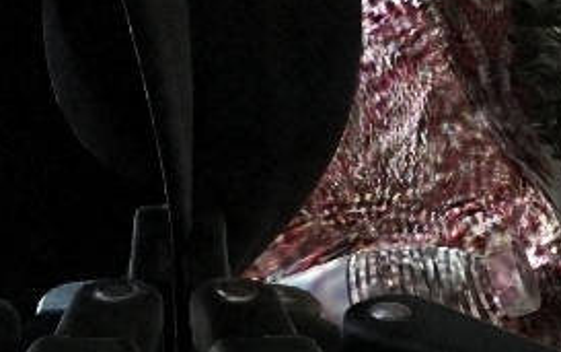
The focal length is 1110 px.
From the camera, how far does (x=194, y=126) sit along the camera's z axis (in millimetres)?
200

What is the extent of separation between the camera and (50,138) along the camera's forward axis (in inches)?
13.43

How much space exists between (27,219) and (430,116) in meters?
0.25

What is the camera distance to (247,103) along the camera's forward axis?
0.684 feet

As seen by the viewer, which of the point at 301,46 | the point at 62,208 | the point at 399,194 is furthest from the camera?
the point at 399,194

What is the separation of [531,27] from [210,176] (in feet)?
1.29

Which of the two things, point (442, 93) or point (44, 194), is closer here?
point (44, 194)

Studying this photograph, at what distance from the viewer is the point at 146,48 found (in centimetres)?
14.0

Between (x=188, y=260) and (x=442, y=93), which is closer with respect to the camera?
(x=188, y=260)

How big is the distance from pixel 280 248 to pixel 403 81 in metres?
0.12

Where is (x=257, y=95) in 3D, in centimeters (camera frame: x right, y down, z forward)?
(-0.4, -1.5, 21.0)

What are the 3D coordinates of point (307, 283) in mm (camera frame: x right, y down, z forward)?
(12, 48, 503)

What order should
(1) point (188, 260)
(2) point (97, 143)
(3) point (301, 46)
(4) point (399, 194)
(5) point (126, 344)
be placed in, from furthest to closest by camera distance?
(4) point (399, 194)
(2) point (97, 143)
(3) point (301, 46)
(1) point (188, 260)
(5) point (126, 344)

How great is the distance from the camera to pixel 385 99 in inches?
21.48

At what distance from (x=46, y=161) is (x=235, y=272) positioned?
109mm

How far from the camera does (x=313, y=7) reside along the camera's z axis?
8.72 inches

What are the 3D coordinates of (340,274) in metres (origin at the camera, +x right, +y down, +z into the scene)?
(0.026, 0.043, 0.495)

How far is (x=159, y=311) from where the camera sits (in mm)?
139

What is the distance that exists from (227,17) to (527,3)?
0.42 m

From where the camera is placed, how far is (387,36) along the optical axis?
53.3 cm

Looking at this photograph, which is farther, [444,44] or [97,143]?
[444,44]

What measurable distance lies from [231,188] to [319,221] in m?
0.36

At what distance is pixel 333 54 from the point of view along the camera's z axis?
0.763 feet
